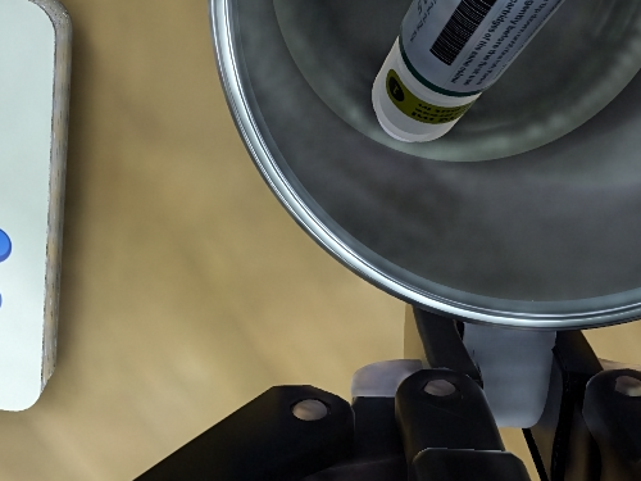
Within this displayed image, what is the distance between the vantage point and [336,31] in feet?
0.650

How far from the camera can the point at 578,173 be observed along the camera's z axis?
17.3cm

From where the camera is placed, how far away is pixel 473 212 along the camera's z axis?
0.164 metres

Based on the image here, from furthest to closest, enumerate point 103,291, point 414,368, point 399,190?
point 103,291 → point 399,190 → point 414,368

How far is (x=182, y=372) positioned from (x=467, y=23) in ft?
0.416

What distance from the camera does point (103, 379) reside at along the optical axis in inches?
9.27

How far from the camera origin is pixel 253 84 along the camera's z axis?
11.9 cm

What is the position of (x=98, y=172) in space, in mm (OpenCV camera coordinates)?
(-53, -16, 217)

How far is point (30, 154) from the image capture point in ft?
0.653

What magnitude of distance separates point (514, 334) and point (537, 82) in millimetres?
82

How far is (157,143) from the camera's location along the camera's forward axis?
21.4 cm

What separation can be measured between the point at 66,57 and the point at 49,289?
2.14 inches

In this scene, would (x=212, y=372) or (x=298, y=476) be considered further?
(x=212, y=372)

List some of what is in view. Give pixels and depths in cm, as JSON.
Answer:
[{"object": "green marker", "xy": [477, 31], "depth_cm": 14.6}]

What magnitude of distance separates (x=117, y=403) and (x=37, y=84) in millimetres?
88

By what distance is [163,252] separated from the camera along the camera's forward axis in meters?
0.224

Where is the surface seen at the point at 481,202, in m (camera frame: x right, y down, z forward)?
(0.030, -0.007, 0.170)

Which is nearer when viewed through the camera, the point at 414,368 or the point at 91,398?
the point at 414,368
